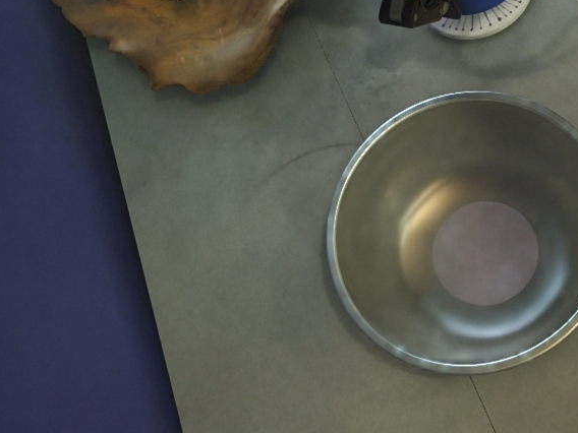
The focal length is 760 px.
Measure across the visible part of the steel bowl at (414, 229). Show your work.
Actual size ≈ 19.5 cm
Edge pixels: (472, 91), (472, 375)
Size in pixels = 375 − 91 = 284 px
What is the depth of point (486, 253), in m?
0.571
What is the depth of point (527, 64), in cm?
62.4
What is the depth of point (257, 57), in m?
0.653
